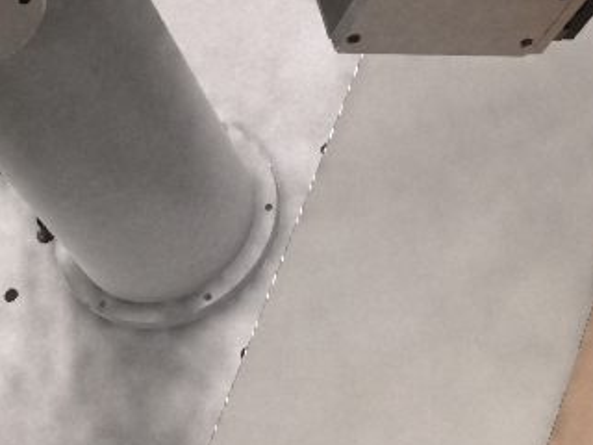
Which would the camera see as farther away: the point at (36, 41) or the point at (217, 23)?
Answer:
Seen from the camera, of the point at (36, 41) and the point at (217, 23) the further one is the point at (217, 23).
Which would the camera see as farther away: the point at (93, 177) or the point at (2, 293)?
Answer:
Seen from the camera, of the point at (93, 177) and the point at (2, 293) the further one is the point at (2, 293).
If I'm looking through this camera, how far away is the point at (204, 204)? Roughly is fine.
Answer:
By my estimate, the point at (204, 204) is 1.12 m from the camera.
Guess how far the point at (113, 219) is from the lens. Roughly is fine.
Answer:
The point at (113, 219) lies at roughly 1.07 m from the camera.
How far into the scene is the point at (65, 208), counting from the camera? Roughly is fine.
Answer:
From the lens, the point at (65, 208) is about 1.06 m away.
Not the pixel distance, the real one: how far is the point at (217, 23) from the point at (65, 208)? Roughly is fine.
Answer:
The point at (217, 23) and the point at (65, 208) sit about 0.32 m from each other.
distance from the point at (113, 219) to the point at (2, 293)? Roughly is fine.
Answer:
The actual distance between the point at (113, 219) and the point at (2, 293) is close to 0.21 m.
